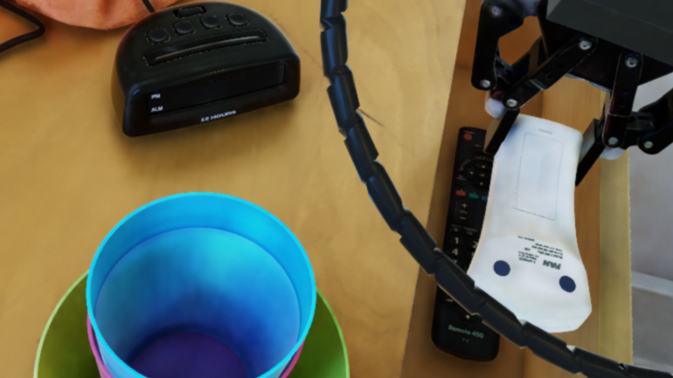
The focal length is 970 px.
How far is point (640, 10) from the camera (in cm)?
38.8
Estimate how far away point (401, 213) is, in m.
0.354
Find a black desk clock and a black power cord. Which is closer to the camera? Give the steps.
Black desk clock: at (211, 55), depth ~ 51.3 cm
Black power cord: at (146, 2), depth ~ 58.0 cm
Depths: 51.3 < 58.0
Answer: black desk clock
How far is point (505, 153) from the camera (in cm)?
54.9
